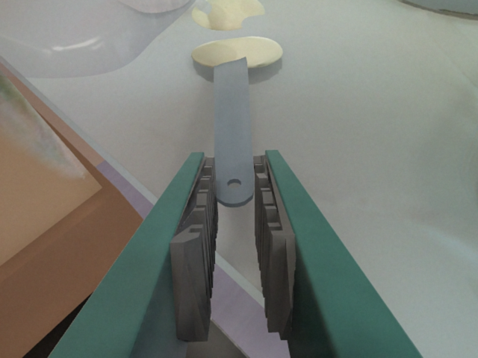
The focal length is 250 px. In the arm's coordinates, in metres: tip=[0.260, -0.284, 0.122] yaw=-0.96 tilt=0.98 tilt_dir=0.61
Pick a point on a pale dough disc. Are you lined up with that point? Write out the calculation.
Pale dough disc: at (236, 10)
Going straight down, the gripper lands at: (238, 238)
Gap right in the picture: about 0.002 m
Gap up in the picture: about 0.227 m
Picture right, in the arm's axes = (cos(yaw), sin(yaw)) = (cos(-0.96), sin(-0.96)) = (0.574, -0.819)
Picture up, in the arm's axes = (-sin(yaw), cos(yaw)) = (0.819, 0.574)
Move = gap right * picture right + gap up * picture up = 0.002 * (0.574, -0.819) + 0.227 * (0.819, 0.574) = (0.187, 0.129) m
New position = tip + move = (0.260, -0.284) + (0.187, 0.129) = (0.447, -0.155) m
Distance to move = sqrt(0.187^2 + 0.129^2) = 0.227 m
Lined up (within 0.02 m)? 0.227 >= 0.02, so no
